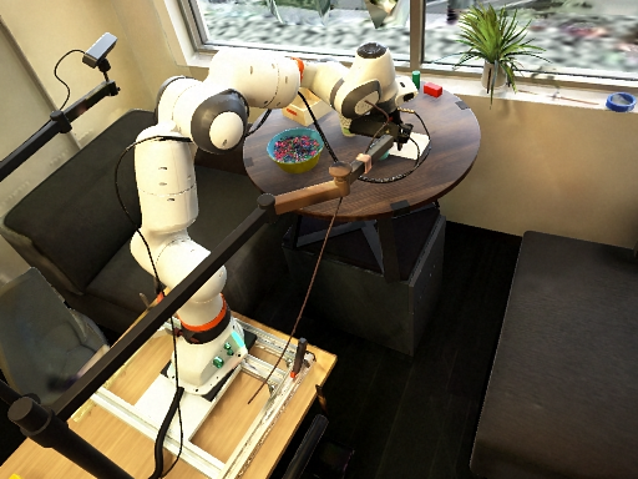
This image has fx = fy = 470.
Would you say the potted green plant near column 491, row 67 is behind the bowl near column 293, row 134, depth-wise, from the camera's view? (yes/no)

Yes

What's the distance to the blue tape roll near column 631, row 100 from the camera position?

About 1.78 m

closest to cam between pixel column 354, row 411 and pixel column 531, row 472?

Pixel column 531, row 472

